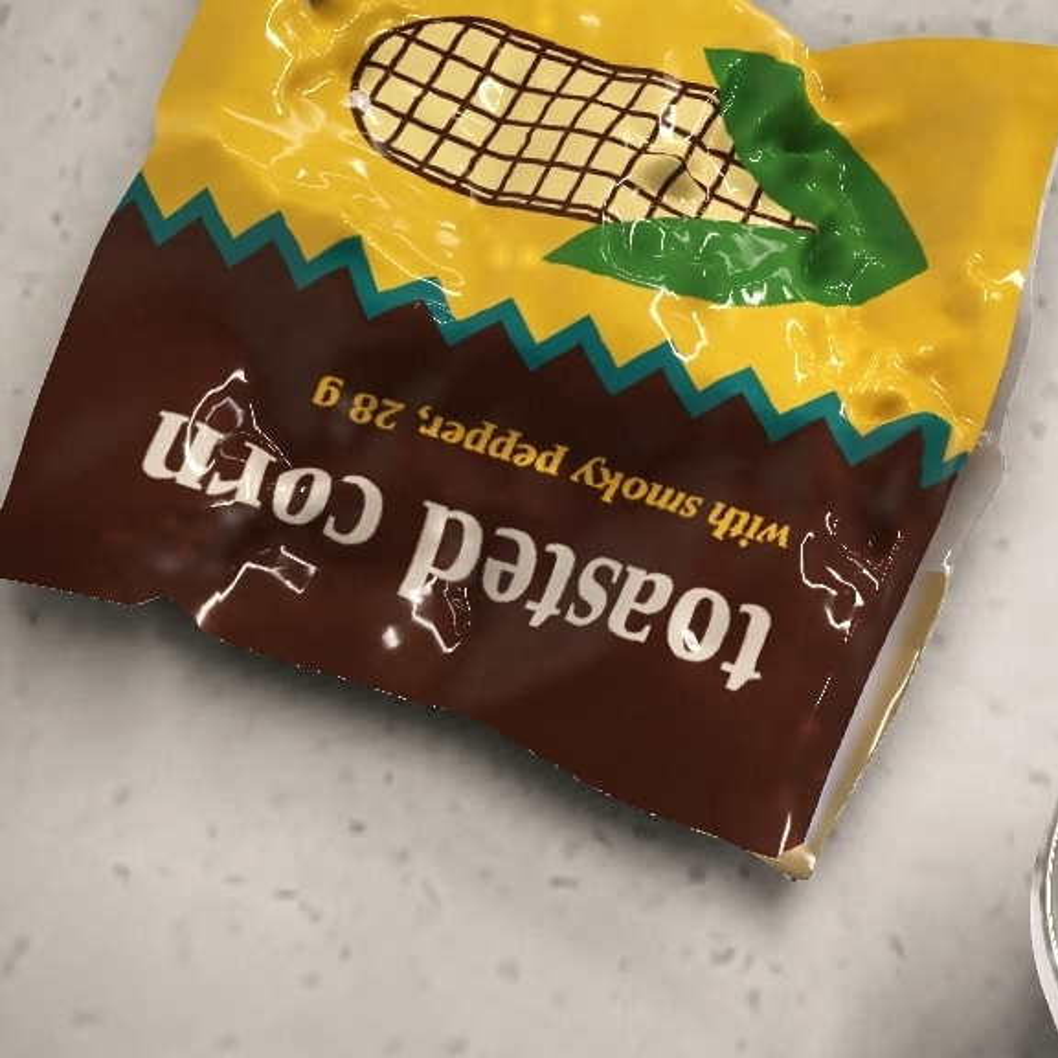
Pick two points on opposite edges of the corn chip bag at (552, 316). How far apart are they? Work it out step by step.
Real span ~ 13.0 cm
Endpoints: (145, 160), (999, 487)
Span in the image = sqrt((999 - 145)**2 + (487 - 160)**2) = 914 px
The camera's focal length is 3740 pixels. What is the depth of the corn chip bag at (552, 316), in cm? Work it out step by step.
Depth = focal length * real span / span in the image = 3740 * 13.0 / 914 = 53.2 cm
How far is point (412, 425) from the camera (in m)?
0.523
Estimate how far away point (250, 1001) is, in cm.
52.7
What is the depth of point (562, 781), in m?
0.531
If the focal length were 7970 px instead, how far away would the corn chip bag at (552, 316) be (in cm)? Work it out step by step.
Depth = focal length * real span / span in the image = 7970 * 13.0 / 914 = 113.4 cm
